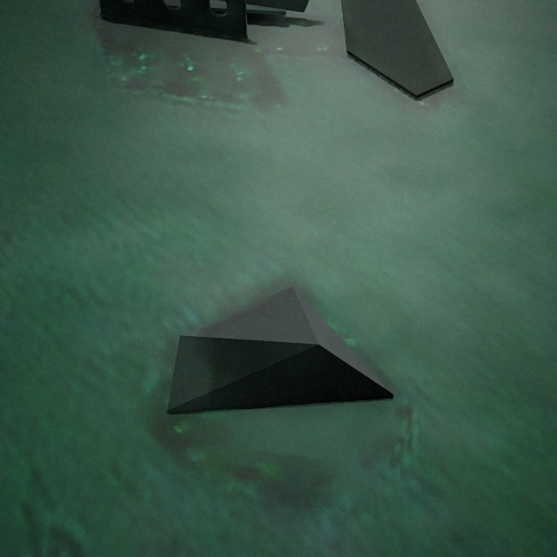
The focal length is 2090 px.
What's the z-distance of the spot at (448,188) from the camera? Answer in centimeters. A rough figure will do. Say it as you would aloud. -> sixty-five centimetres
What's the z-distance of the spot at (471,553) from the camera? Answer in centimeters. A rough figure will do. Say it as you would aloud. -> fifty-two centimetres
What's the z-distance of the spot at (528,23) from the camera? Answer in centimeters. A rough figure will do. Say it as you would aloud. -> seventy-four centimetres
